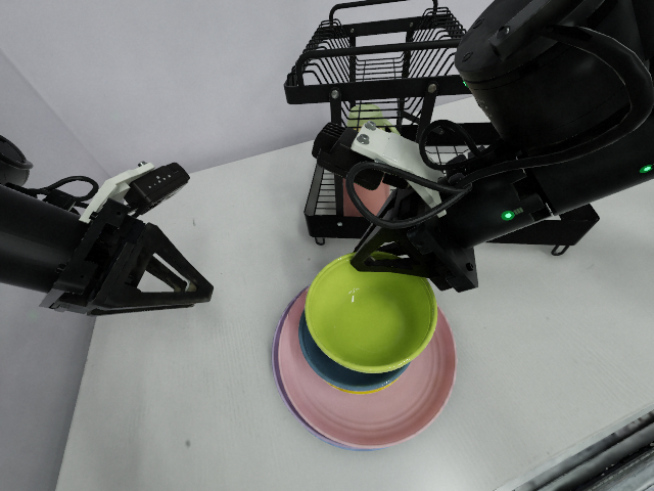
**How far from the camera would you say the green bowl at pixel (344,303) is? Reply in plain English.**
I'd estimate 28.2 cm.

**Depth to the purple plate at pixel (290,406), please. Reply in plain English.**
The depth is 27.5 cm.

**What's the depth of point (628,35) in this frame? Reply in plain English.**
About 9.7 cm from the camera.

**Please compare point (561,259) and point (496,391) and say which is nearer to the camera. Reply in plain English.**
Point (496,391) is nearer the lens.

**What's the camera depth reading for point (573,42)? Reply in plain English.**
That's 8.4 cm.

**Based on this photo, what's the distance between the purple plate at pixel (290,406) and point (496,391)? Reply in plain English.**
I'd say 23.0 cm.

